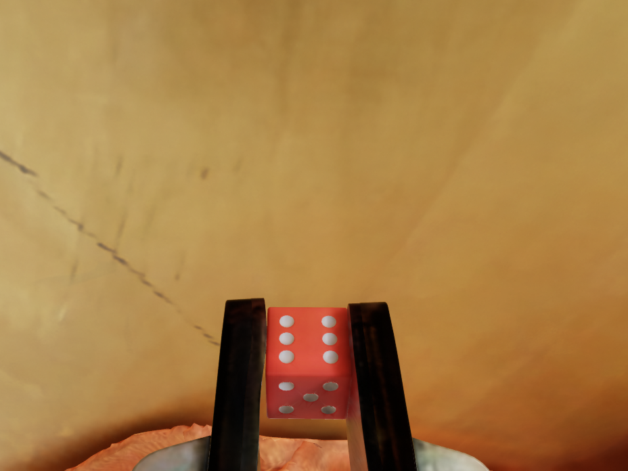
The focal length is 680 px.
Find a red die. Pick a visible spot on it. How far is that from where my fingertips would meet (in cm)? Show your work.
Where the fingertips would meet: at (305, 335), depth ≈ 12.5 cm
Red die: at (315, 361), depth ≈ 11.2 cm
Forward = object depth − fingertip depth = 11.2 − 12.5 = -1.3 cm
Right of the fingertips ≈ 0.1 cm
Down from the fingertips ≈ 0.2 cm
Total distance = √(forward² + right² + down²) = √((-1.3)² + 0.1² + 0.2²) = 1.3 cm
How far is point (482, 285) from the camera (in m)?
0.184
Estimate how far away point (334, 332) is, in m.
0.117
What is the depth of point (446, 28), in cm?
13.1
